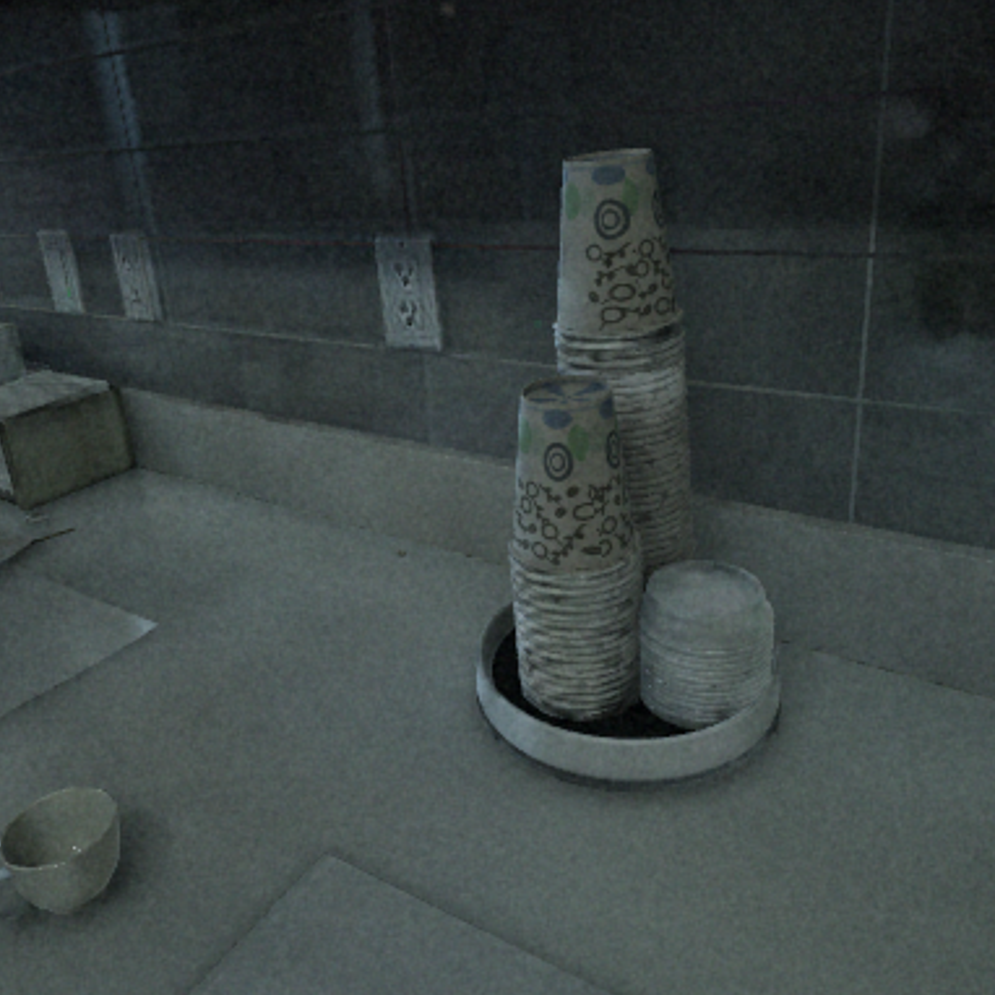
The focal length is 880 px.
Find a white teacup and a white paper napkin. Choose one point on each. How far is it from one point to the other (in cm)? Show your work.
White teacup: at (53, 853), depth ~ 53.1 cm
White paper napkin: at (6, 629), depth ~ 80.9 cm
Difference across the image ~ 19.2 cm
Depth difference = 80.9 - 53.1 = 27.8 cm
Distance = sqrt(difference across the image**2 + depth difference**2) = sqrt(19.2**2 + 27.8**2) = 33.8 cm
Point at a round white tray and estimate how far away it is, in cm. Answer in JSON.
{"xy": [660, 748], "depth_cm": 54.9}
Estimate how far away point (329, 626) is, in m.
0.78
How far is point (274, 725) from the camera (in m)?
0.65
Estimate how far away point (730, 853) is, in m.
0.51
